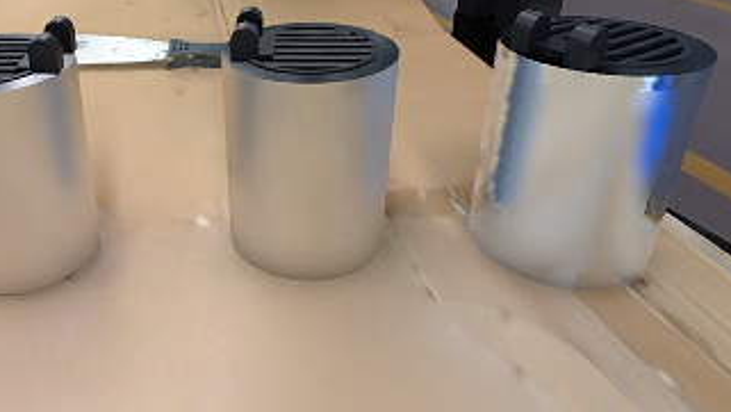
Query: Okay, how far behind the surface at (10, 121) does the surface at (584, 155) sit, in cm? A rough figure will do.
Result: My estimate is 6 cm.
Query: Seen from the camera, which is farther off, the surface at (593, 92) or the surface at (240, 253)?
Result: I think the surface at (240, 253).
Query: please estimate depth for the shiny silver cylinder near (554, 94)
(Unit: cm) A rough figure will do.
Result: I'd estimate 28 cm.
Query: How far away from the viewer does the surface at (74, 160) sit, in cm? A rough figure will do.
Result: 27 cm or so.
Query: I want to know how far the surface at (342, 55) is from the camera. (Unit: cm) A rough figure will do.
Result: Roughly 28 cm from the viewpoint.
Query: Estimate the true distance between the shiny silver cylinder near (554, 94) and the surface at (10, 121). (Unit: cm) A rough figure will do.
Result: About 23 cm apart.
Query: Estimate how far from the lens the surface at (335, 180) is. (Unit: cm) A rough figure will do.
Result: Roughly 28 cm.
